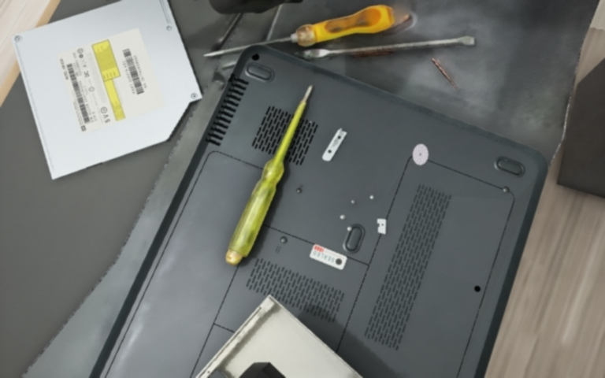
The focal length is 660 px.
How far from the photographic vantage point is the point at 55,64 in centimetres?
53.6

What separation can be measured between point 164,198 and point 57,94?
0.124 meters

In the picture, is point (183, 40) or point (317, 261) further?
point (183, 40)

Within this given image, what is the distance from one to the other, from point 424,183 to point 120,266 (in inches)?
9.18

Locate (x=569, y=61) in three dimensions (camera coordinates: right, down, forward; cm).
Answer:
(22.4, -10.7, 55.5)

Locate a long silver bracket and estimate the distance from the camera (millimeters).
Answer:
(335, 145), 483 millimeters

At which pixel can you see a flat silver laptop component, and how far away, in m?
[79,72], 0.534 m

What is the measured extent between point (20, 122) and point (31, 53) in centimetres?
5.9

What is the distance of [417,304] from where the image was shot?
45.6 centimetres

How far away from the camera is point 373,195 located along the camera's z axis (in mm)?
476

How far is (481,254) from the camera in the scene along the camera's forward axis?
467 millimetres

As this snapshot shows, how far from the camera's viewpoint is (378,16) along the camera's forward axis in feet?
1.748

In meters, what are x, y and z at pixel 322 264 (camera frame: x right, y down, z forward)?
(0.014, 0.052, 0.461)

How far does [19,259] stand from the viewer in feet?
1.628

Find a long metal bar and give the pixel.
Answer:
(313, 53)

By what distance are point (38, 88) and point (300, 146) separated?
220 mm

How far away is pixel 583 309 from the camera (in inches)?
30.40

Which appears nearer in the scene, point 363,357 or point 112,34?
point 363,357

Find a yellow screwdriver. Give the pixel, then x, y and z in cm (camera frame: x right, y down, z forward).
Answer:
(381,19), at (6.4, -13.7, 53.4)

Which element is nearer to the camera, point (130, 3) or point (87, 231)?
point (87, 231)

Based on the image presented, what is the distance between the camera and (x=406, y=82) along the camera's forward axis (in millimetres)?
541
